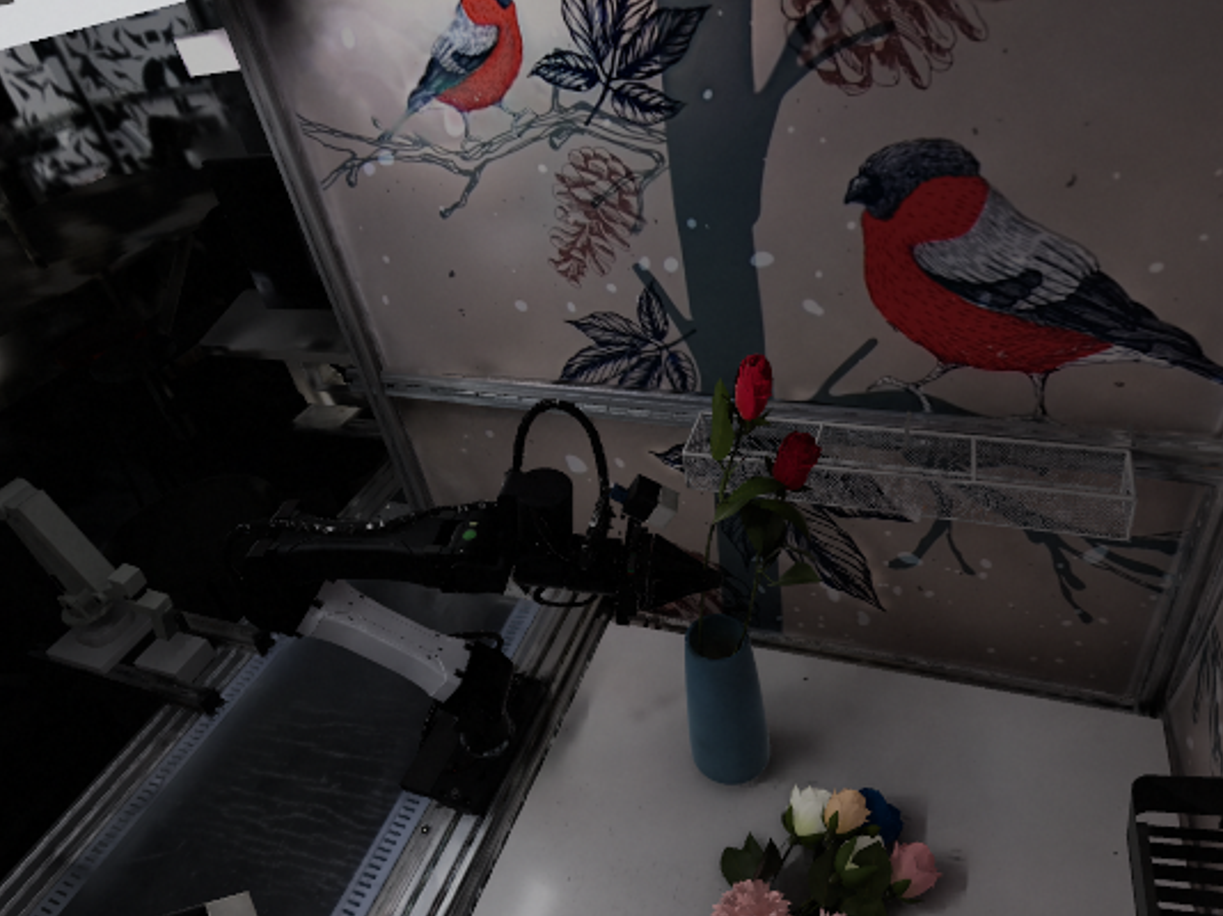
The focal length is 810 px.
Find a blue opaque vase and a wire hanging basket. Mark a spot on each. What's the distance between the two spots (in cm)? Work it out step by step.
Blue opaque vase: pixel (722, 715), depth ≈ 88.9 cm
Wire hanging basket: pixel (972, 443), depth ≈ 83.4 cm
Offset across the image ≈ 38.9 cm
Depth offset = 88.9 - 83.4 = 5.5 cm
Straight-line distance = √(offset across the image² + depth offset²) = √(38.9² + 5.5²) = 39.3 cm
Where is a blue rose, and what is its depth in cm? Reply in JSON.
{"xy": [880, 823], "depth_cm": 85.8}
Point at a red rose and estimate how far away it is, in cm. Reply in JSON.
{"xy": [745, 395], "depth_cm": 66.8}
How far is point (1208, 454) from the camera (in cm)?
76.6
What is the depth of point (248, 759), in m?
1.125
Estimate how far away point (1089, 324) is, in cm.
77.3
